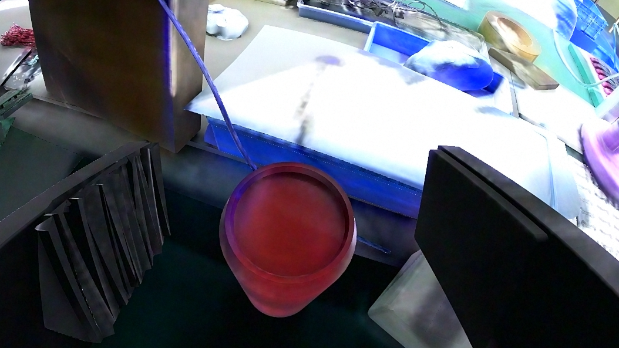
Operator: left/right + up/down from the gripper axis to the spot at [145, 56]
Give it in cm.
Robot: 12.3 cm to the left, then 4.8 cm up.
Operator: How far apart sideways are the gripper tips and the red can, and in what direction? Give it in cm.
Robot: 0.8 cm to the left.
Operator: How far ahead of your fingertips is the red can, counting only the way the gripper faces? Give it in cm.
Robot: 2.3 cm.
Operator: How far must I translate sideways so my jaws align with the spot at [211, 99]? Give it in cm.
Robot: 7.3 cm to the left.
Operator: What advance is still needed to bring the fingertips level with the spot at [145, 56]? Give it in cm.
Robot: 16.7 cm.
